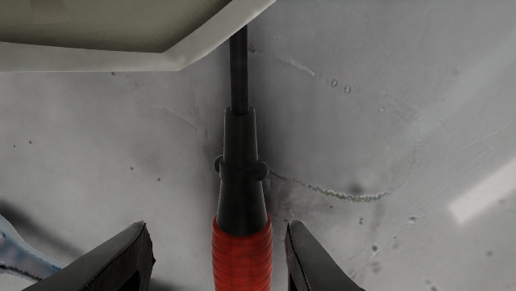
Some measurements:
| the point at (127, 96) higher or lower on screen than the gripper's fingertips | Higher. |
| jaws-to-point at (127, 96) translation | 3cm to the left / 3cm up / 3cm forward. |
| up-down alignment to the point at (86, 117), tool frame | 2cm up. |
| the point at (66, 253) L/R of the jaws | Left. |
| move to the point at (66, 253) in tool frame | 7cm to the left / 4cm down / 4cm forward. |
